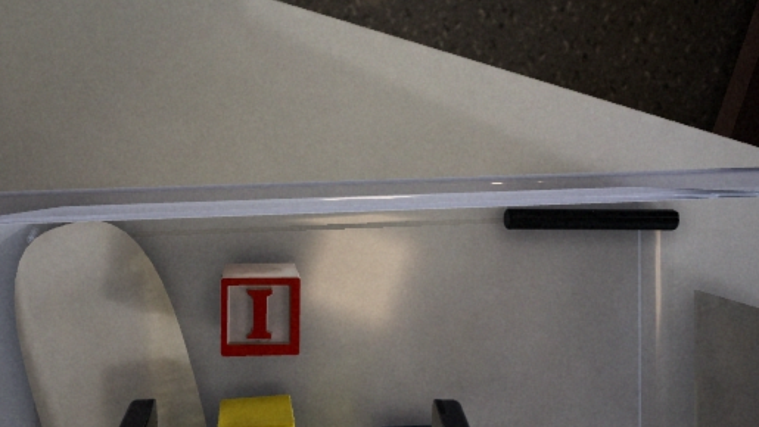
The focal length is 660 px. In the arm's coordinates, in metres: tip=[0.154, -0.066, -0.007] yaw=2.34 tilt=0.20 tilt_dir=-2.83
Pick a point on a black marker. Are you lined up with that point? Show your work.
Black marker: pixel (668, 218)
Going straight down, the gripper lands at: (281, 332)
Gap right in the image ≈ 0.167 m
Gap up in the image ≈ 0.040 m
Image right, in the arm's axes = (cos(yaw), sin(yaw)) = (cos(2.34), sin(2.34)) = (-0.696, 0.718)
Image up, in the arm's axes = (-sin(yaw), cos(yaw)) = (-0.718, -0.696)
Move = gap right · image right + gap up · image up = 0.167 · (-0.696, 0.718) + 0.040 · (-0.718, -0.696) = (-0.145, 0.092) m
New position = tip + move = (0.154, -0.066) + (-0.145, 0.092) = (0.009, 0.026) m
Distance to move = √((-0.145)² + 0.092²) = 0.172 m
Lined up (within 0.02 m)? 0.172 ≥ 0.02, so no
